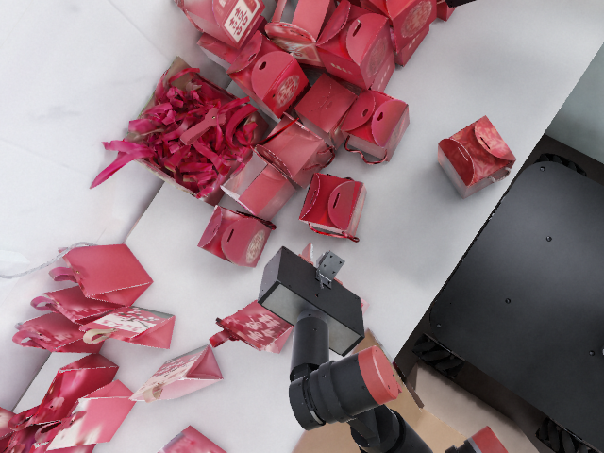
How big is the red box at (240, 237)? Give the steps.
Physical size ≈ 12.6 cm
Edge pixels: (207, 222), (264, 248)
Size in the image = √((264 - 207)² + (248 - 222)²) = 63 px
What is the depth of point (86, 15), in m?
0.707
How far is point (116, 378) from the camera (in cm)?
101.2
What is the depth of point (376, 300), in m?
0.914
